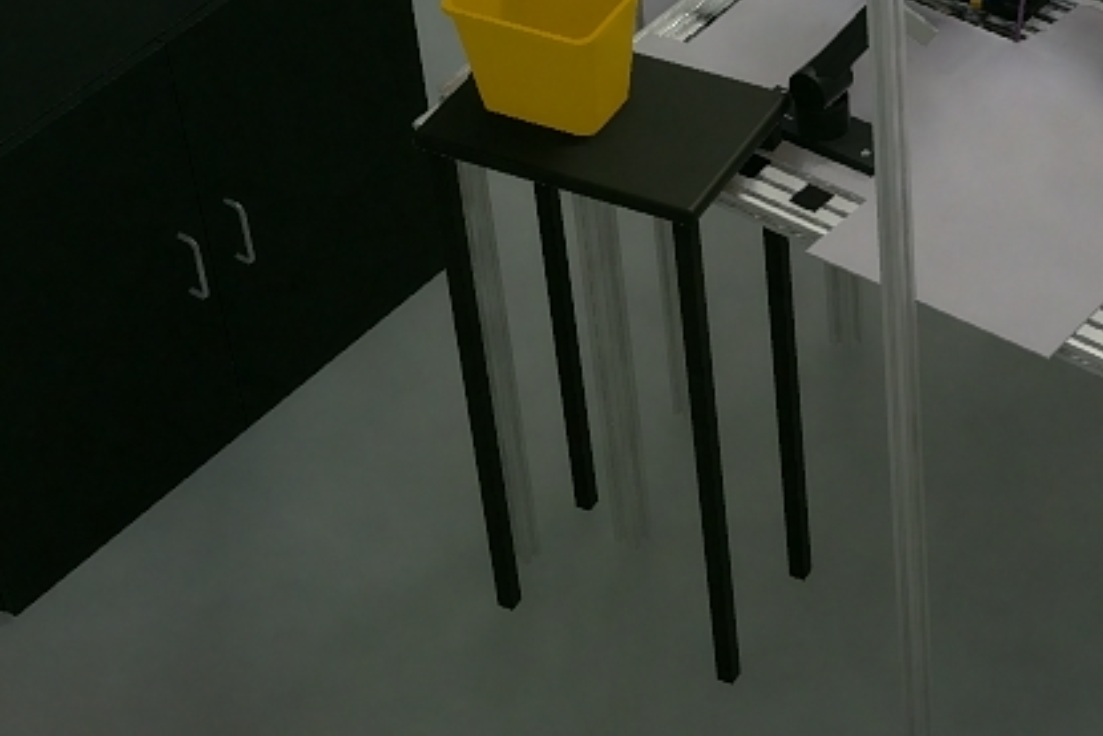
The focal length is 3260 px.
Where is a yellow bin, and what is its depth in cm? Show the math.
Position in the image: (524, 67)
Opposite edges: (444, 12), (629, 60)
Apparent size = sqrt((629 - 444)^2 + (60 - 12)^2) = 191 px
Physical size: about 22.9 cm
Depth = focal length * physical size / apparent size = 3260 * 22.9 / 191 = 390.9 cm
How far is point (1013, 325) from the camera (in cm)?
376.7
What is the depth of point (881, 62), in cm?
358.8
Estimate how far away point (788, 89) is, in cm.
410.1
